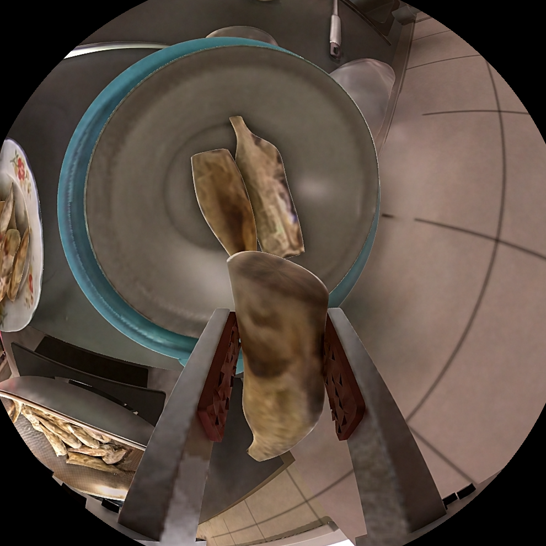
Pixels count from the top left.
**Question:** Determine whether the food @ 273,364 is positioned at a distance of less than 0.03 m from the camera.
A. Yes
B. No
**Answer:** B

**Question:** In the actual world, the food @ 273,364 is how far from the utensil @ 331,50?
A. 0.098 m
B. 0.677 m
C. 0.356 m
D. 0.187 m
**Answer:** C

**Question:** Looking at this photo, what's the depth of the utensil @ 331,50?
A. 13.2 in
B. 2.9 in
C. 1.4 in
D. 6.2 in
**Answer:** D

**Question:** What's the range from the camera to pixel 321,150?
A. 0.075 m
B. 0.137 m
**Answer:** B

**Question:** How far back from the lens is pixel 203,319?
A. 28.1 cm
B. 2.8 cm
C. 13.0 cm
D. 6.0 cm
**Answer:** C

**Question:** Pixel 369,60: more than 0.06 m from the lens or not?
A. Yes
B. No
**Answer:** A

